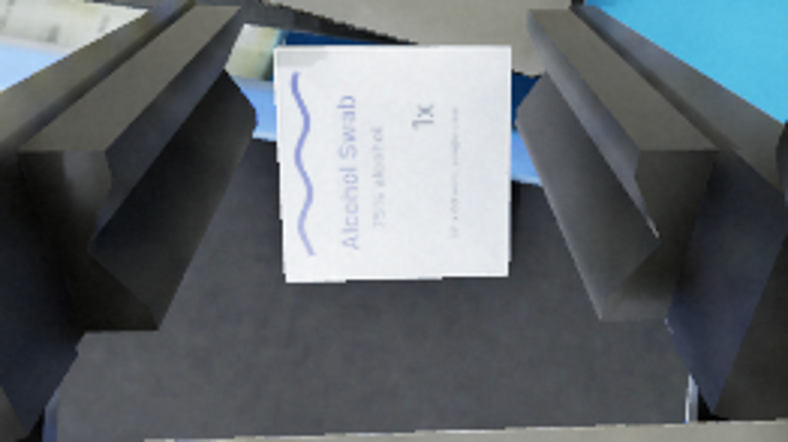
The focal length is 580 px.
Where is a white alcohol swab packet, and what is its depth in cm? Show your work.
Location: (422, 157)
Opposite edges: (280, 165), (510, 165)
Span in the image = 510 − 280 = 230 px
True span ≈ 5.1 cm
Depth = focal length × true span / span in the image = 580 × 5.1 / 230 = 12.9 cm
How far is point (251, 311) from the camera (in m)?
0.131
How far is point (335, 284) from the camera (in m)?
0.134
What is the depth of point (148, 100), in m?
0.061
